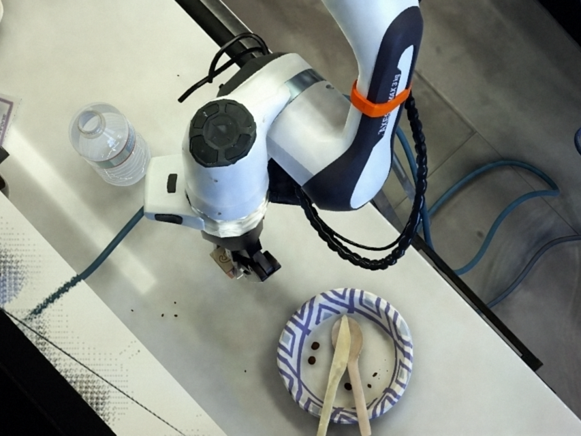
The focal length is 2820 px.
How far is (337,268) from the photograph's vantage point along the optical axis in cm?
315.4

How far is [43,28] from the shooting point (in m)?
3.271

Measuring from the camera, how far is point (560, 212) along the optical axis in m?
4.013

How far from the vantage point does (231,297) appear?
316.7 cm

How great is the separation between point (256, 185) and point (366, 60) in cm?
19.8

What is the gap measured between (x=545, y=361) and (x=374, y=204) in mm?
508

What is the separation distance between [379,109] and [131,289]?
53.6cm

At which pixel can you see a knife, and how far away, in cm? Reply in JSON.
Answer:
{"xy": [340, 356], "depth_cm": 310.7}

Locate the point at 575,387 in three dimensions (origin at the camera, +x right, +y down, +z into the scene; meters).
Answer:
(0.400, 0.239, 3.956)

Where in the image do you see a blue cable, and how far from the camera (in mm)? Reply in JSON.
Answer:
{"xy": [550, 182], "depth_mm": 4012}

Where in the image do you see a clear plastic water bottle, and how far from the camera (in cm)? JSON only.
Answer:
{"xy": [112, 144], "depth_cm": 306.1}

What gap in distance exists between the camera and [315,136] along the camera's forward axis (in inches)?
111.31

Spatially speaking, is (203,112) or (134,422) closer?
(134,422)

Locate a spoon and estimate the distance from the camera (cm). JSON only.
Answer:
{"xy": [355, 382], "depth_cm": 308.9}

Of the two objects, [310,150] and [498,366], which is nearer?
[310,150]

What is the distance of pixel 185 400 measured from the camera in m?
2.406

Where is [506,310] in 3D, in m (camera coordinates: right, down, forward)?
(0.306, 0.132, 3.995)

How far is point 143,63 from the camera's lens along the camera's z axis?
3.242m

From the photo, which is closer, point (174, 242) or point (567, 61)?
point (174, 242)

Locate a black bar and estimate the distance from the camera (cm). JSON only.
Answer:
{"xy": [530, 357], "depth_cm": 321.6}

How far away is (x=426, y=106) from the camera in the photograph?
13.378ft

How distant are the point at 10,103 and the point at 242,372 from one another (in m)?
0.422
